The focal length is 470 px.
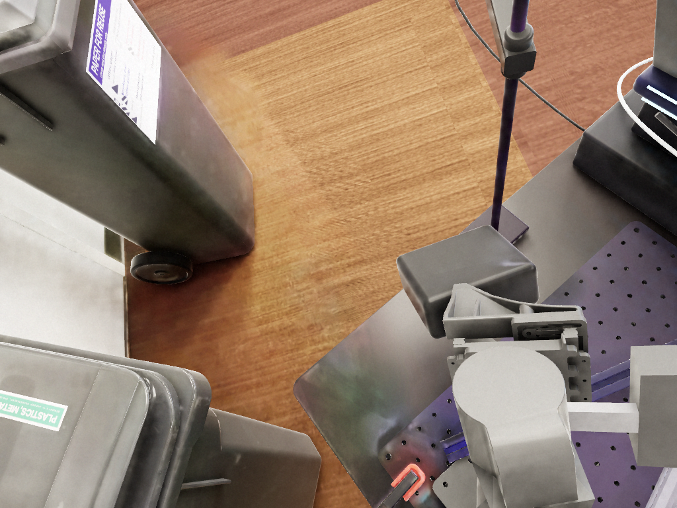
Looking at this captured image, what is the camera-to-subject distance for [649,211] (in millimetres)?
618

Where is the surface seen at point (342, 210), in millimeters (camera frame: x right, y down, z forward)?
(15, -151, 1647)

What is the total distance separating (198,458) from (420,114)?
1409 mm

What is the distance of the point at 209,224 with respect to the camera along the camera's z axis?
4.698 ft

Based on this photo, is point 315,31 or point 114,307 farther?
point 315,31

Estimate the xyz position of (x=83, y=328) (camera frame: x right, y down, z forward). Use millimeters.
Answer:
(-797, 233, 1476)

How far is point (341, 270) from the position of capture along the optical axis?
1564 mm

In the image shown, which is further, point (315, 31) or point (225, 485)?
point (315, 31)

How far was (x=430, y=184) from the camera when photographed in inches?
63.11

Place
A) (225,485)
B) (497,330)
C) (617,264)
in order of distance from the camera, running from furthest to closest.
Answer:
(225,485) → (617,264) → (497,330)

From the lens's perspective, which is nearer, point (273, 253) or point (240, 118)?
point (273, 253)

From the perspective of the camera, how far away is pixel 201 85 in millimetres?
2049

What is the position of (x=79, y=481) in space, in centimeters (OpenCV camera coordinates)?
(-29.5, 25.8, 53.7)

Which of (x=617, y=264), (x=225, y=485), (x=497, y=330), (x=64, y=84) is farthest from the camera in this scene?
(x=64, y=84)

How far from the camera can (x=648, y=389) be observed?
29.1cm

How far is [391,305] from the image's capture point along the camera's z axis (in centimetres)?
66.8

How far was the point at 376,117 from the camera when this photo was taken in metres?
1.761

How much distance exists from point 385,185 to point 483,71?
22.34 inches

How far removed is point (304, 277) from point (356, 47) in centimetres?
99.2

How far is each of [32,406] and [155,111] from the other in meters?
0.748

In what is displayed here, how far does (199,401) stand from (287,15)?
1.923m

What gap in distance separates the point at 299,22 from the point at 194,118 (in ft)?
3.169

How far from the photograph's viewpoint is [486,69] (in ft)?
5.649
